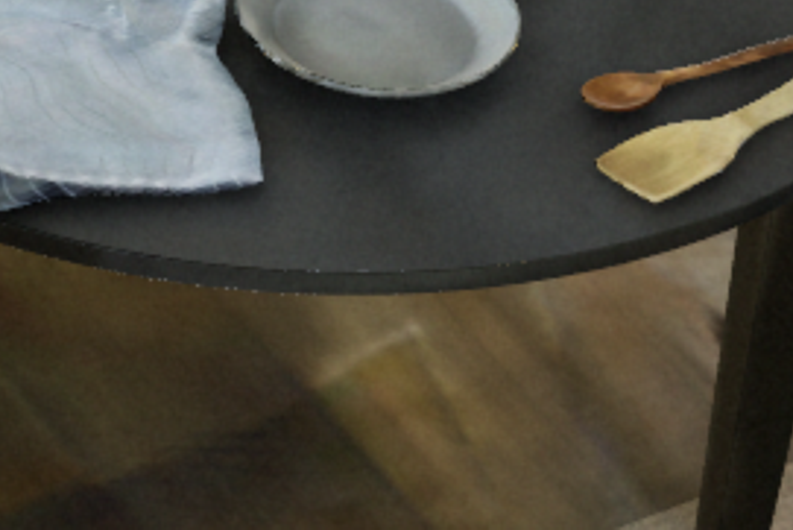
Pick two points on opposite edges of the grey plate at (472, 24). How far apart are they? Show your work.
Real size ≈ 20.2 cm
Opposite edges: (237, 16), (520, 16)
Apparent size = 520 - 237 = 283 px
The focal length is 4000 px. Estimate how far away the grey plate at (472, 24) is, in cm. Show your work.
Distance = focal length · real size / apparent size = 4000 · 20.2 / 283 = 285.5 cm
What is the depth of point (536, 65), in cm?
281.5
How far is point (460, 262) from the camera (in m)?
2.621
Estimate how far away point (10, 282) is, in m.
3.700
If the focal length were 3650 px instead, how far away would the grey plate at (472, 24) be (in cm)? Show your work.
Distance = focal length · real size / apparent size = 3650 · 20.2 / 283 = 260.5 cm
